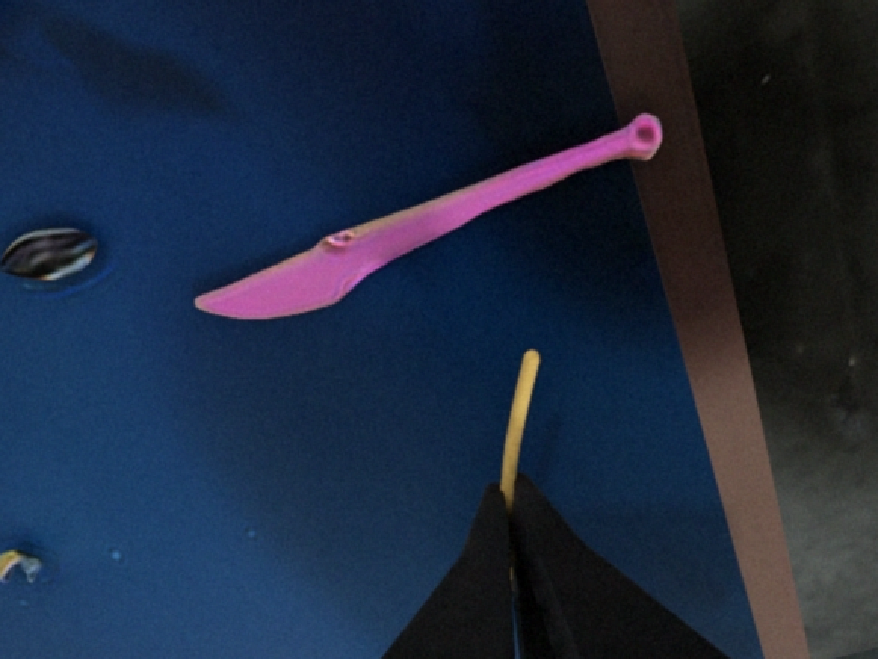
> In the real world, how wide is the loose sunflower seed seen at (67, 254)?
1.2 centimetres
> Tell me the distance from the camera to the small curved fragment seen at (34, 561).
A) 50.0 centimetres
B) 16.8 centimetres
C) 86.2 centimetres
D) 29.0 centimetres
B
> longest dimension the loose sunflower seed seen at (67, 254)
1.9 centimetres
